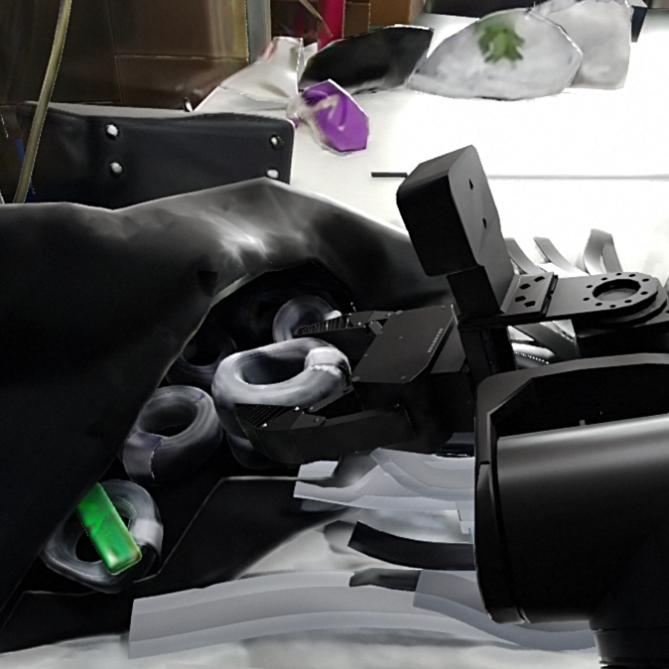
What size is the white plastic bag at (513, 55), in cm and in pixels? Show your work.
Actual span ≈ 34.0 cm
Opposite edges: (429, 55), (582, 55)
Apparent span = 582 − 429 = 153 px
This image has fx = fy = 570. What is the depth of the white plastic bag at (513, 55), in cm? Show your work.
Distance = focal length × actual span ÷ apparent span = 570 × 34.0 ÷ 153 = 126.7 cm
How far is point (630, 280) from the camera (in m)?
0.271
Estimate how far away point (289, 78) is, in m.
1.292
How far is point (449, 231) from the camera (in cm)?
25.8
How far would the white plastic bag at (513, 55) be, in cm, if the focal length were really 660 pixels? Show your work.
Distance = focal length × actual span ÷ apparent span = 660 × 34.0 ÷ 153 = 146.7 cm
